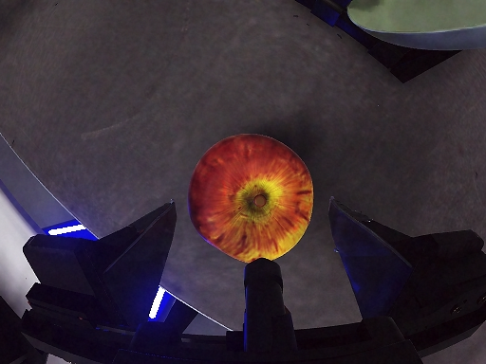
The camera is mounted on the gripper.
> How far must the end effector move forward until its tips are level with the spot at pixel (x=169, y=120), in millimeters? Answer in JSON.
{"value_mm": 59}
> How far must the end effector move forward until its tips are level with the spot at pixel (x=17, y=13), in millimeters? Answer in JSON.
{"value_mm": 126}
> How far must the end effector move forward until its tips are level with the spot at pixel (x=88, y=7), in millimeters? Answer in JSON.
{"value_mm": 110}
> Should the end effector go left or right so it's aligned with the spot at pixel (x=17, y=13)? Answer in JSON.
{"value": "left"}
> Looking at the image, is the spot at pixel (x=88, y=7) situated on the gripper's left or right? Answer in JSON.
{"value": "left"}
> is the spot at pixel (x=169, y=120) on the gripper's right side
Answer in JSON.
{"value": false}
